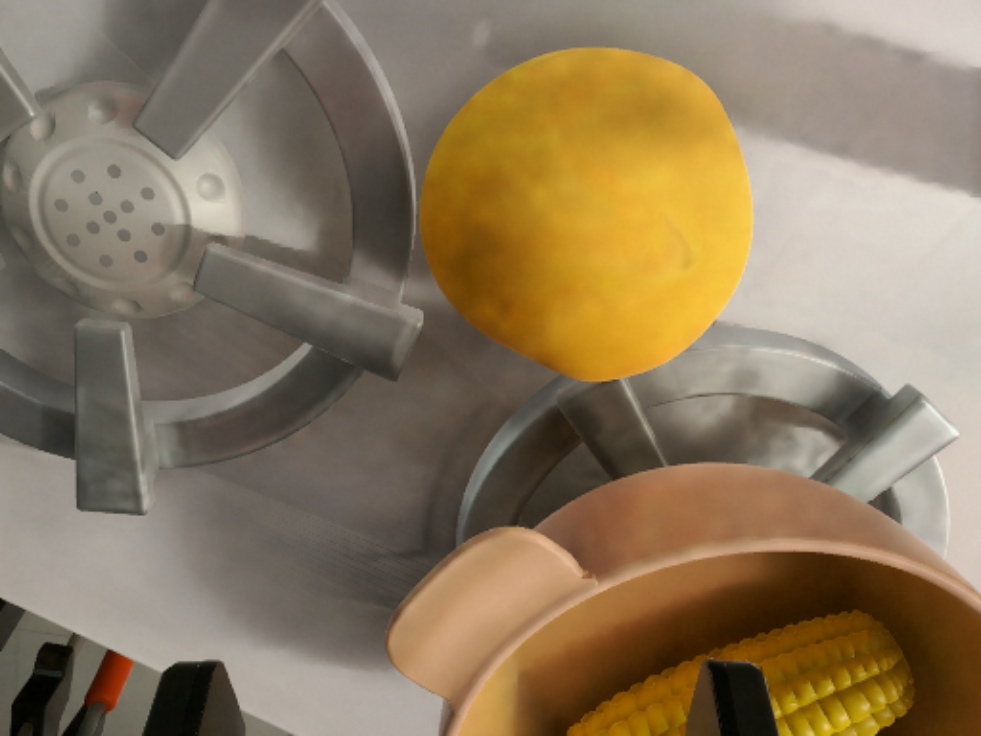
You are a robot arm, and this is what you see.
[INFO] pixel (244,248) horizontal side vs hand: Left.
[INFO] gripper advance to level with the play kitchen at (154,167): 11.0 cm.
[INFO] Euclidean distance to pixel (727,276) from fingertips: 8.2 cm.
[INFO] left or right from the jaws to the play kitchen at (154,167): Left.
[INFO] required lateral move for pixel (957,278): Right.
